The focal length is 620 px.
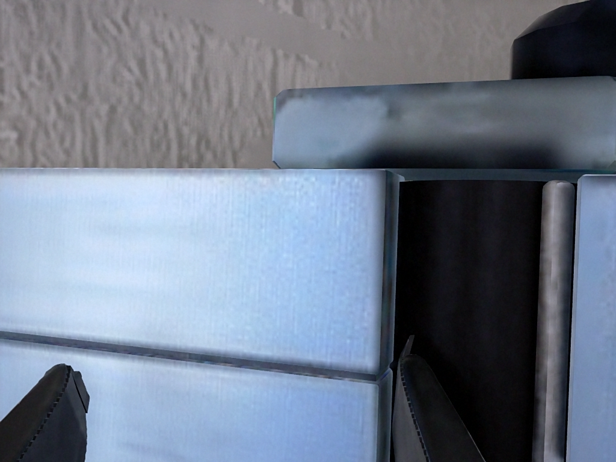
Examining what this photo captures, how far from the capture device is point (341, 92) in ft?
0.397

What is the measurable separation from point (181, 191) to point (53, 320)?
0.135 feet

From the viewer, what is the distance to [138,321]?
12.5 centimetres

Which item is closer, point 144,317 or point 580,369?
point 580,369

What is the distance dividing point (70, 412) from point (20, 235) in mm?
50

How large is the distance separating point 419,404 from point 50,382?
59mm

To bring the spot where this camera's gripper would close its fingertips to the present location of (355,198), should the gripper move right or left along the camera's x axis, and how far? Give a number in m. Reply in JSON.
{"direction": "right", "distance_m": 0.021}

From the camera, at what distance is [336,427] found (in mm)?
112

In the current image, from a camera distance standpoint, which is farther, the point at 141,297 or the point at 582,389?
the point at 141,297

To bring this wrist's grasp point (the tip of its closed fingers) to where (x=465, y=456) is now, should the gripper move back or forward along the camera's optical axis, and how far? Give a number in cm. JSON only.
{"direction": "back", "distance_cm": 2.8}

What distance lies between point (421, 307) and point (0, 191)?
0.310 ft

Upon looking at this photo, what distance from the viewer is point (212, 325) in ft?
0.393

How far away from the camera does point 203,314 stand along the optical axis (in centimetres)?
12.0

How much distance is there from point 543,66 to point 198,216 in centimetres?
7.3

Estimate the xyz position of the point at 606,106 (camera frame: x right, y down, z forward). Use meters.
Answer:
(0.051, -0.021, 0.105)

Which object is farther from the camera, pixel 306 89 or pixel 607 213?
pixel 306 89

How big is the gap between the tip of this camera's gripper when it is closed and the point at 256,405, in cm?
0.9

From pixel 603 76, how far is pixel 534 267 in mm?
35

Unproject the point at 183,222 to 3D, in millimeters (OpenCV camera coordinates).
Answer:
(-24, -2, 122)

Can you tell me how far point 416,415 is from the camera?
0.299ft

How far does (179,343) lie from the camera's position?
122 mm

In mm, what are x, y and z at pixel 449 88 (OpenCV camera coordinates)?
(26, -26, 114)

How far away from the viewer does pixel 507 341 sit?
0.346ft

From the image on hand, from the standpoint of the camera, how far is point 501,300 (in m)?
0.106

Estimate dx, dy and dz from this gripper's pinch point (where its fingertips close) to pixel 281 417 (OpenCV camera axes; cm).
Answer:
(0.7, 0.8, 0.5)
